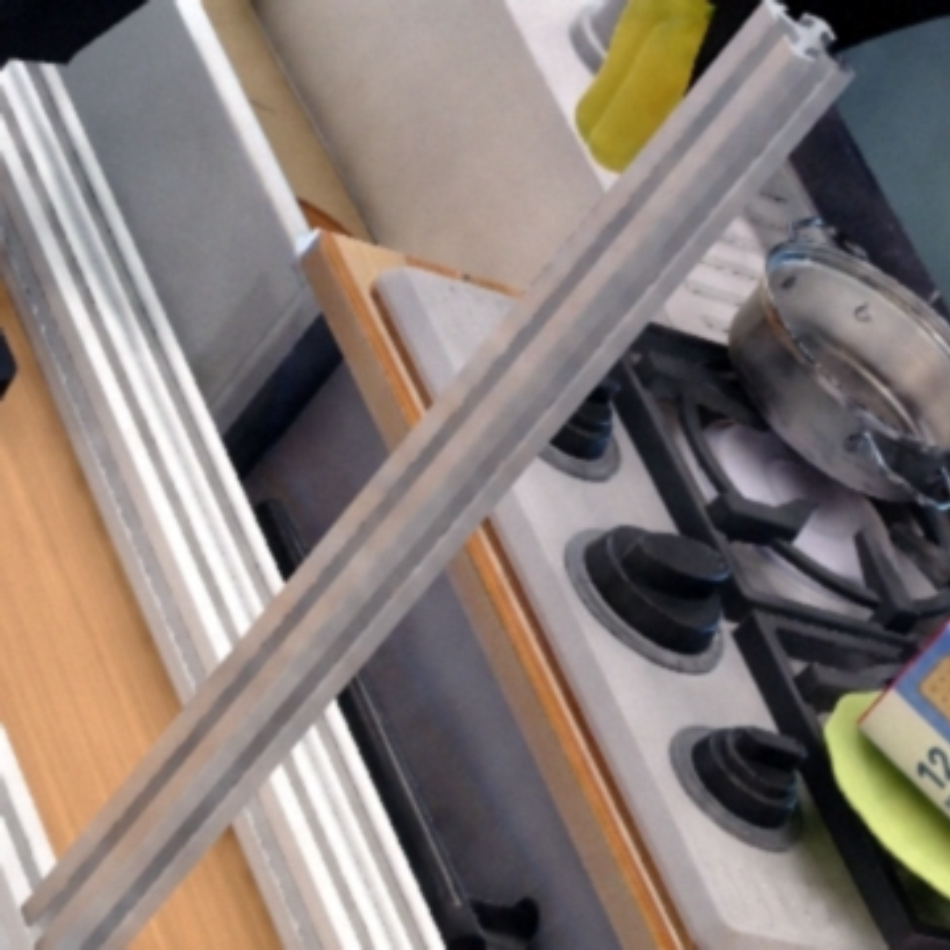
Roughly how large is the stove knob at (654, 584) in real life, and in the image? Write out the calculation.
True span ~ 4.8 cm
Opposite edges: (583, 556), (722, 611)
Span in pixels = sqrt((722 - 583)**2 + (611 - 556)**2) = 149 px
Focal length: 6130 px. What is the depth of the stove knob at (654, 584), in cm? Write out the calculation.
Distance from the camera = focal length * true span / span in pixels = 6130 * 4.8 / 149 = 197.5 cm
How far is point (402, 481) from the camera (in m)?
1.482
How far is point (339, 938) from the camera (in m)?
1.634
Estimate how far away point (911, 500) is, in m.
2.000
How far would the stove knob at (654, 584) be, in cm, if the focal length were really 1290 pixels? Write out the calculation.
Distance from the camera = focal length * true span / span in pixels = 1290 * 4.8 / 149 = 41.6 cm
